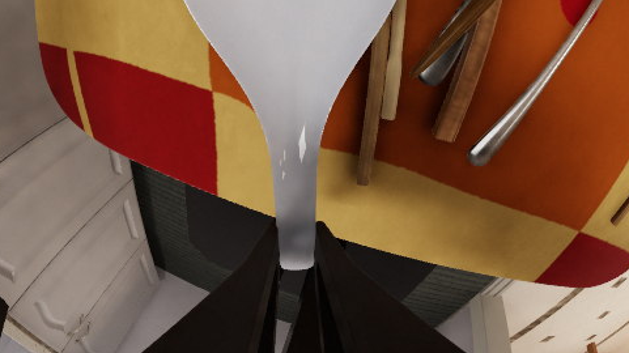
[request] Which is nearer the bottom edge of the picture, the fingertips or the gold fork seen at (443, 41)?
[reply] the fingertips
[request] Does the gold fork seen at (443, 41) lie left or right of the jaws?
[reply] right
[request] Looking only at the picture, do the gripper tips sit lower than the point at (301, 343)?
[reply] no
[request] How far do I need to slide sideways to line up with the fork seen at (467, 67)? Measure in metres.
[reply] right by 0.07
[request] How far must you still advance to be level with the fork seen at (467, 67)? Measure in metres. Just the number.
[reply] 0.03
